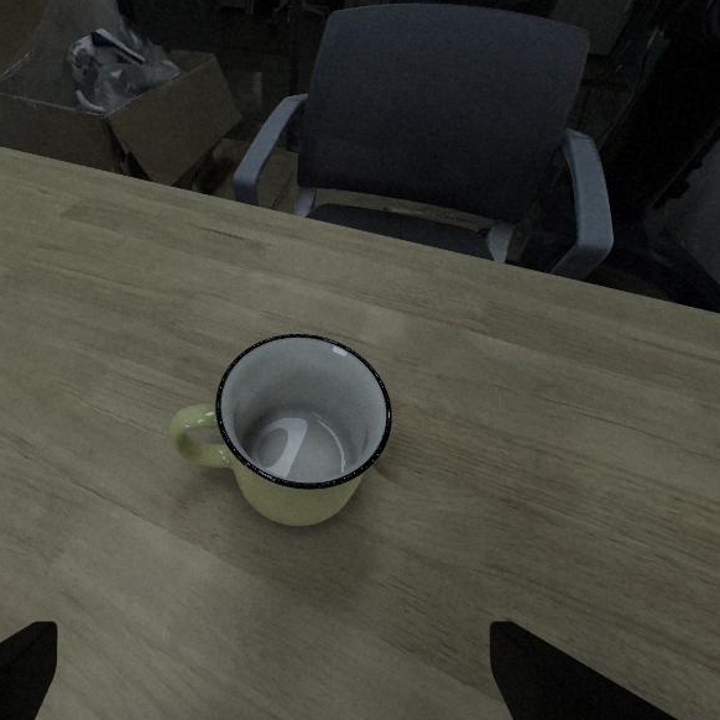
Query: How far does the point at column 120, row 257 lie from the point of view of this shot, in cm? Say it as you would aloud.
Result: Thirty-seven centimetres.
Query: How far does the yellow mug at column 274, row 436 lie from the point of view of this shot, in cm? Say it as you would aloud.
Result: Twenty-eight centimetres.
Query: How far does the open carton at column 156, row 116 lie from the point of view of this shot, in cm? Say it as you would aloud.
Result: One hundred thirteen centimetres.
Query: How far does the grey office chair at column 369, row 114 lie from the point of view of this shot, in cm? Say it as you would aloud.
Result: Seventy-seven centimetres.
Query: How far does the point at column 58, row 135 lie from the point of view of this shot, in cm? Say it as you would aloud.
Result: One hundred three centimetres.
